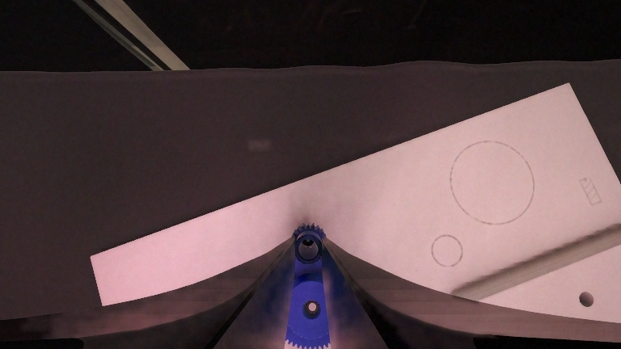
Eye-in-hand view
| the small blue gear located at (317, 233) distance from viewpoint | 10.7 centimeters |
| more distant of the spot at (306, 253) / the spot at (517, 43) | the spot at (517, 43) |
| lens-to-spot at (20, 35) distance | 45.5 centimeters |
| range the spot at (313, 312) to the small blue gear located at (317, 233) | 4.9 centimeters |
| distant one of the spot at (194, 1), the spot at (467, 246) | the spot at (194, 1) |
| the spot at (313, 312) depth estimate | 11.0 centimeters |
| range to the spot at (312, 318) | 10.9 centimeters |
